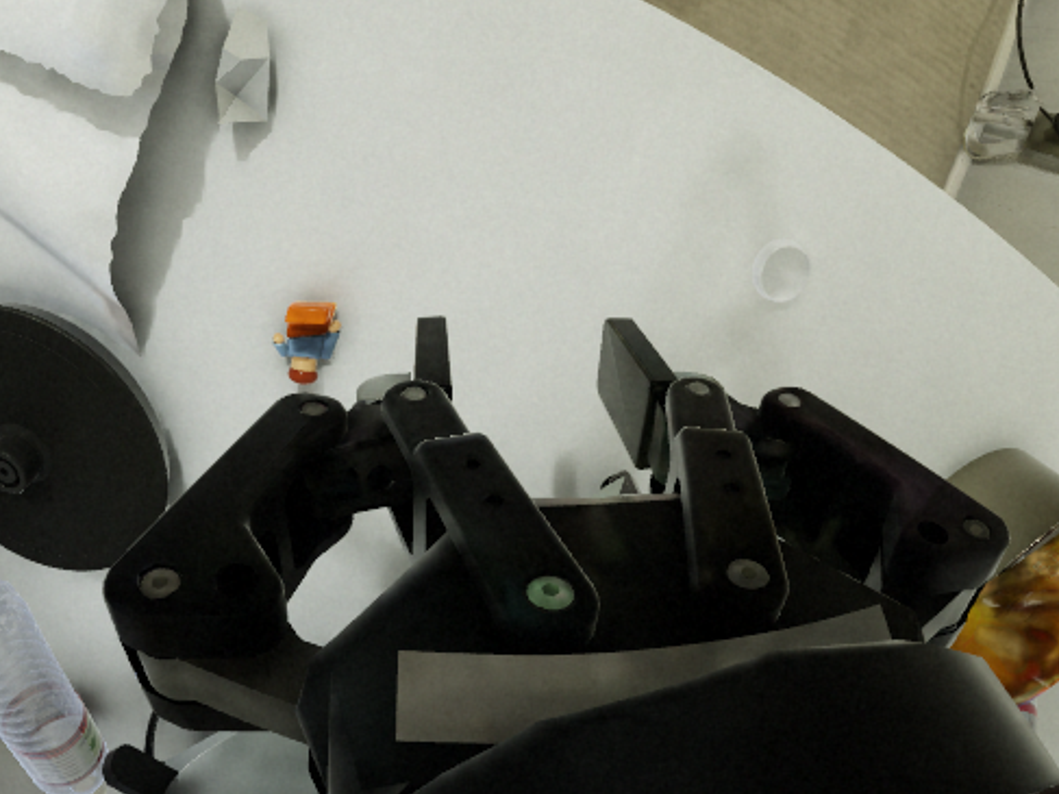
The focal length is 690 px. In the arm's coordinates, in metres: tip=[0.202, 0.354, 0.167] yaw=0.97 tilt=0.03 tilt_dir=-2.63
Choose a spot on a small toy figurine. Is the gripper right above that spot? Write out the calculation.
Small toy figurine: pixel (309, 318)
Going straight down, the gripper lands at: (492, 255)
Error right in the picture ≈ -0.067 m
Error up in the picture ≈ -0.021 m
Picture right, in the arm's axes = (cos(yaw), sin(yaw)) = (cos(0.97), sin(0.97)) = (0.565, 0.825)
Picture up, in the arm's axes = (-sin(yaw), cos(yaw)) = (-0.825, 0.565)
Move = error right · picture right + error up · picture up = -0.067 · (0.565, 0.825) + (-0.021) · (-0.825, 0.565) = (-0.021, -0.067) m
Target = tip + move = (0.202, 0.354) + (-0.021, -0.067) = (0.181, 0.287) m
Length of the move = √((-0.021)² + (-0.067)²) = 0.070 m
Lined up (within 0.02 m)? 0.070 ≥ 0.02, so no
